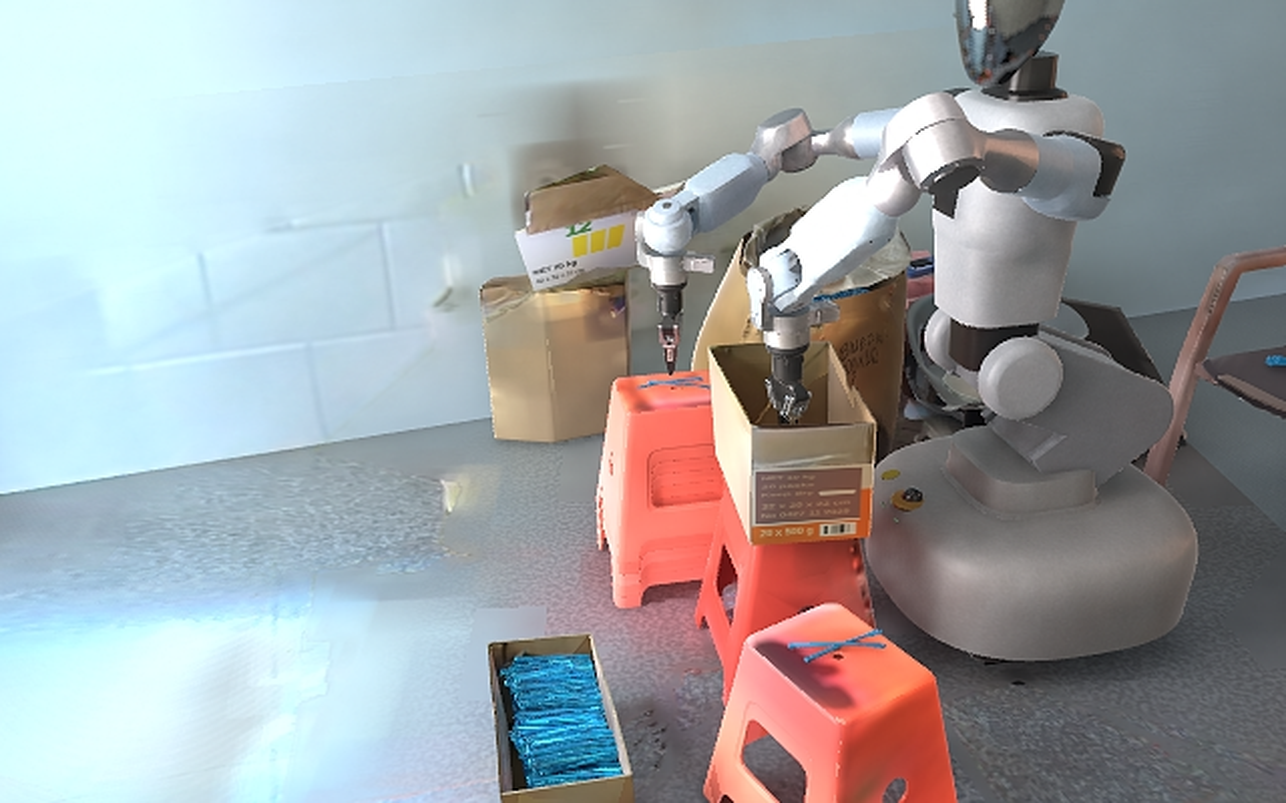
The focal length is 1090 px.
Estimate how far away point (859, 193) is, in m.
1.494
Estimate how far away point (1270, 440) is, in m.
2.818
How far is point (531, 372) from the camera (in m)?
2.854
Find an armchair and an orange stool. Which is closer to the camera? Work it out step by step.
Armchair: at (1224, 278), depth ~ 229.4 cm
Orange stool: at (877, 731), depth ~ 148.7 cm
Compare the depths: 148.7 < 229.4
Closer: orange stool
